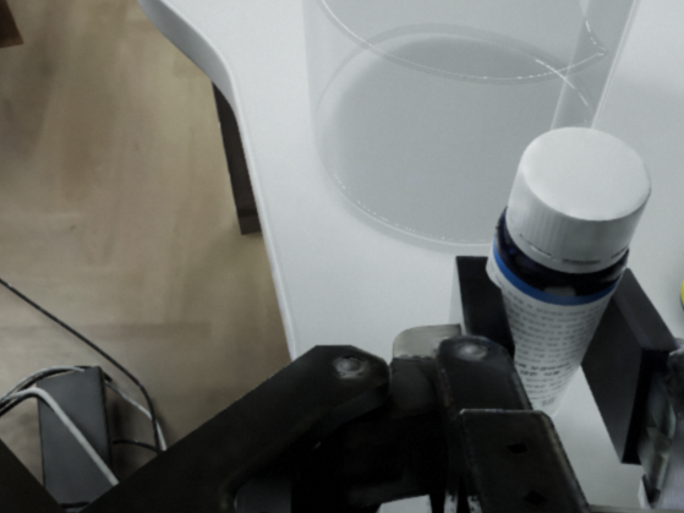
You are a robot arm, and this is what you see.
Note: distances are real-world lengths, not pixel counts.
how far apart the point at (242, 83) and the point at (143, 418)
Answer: Approximately 31.6 in
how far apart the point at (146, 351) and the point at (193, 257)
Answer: Approximately 6.0 in
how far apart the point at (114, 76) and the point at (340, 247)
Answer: Approximately 47.3 in
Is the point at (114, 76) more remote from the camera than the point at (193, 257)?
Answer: Yes
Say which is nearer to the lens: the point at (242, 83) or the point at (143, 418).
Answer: The point at (242, 83)
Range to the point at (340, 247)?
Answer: Approximately 10.0 in
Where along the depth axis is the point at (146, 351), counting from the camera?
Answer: Approximately 42.4 in
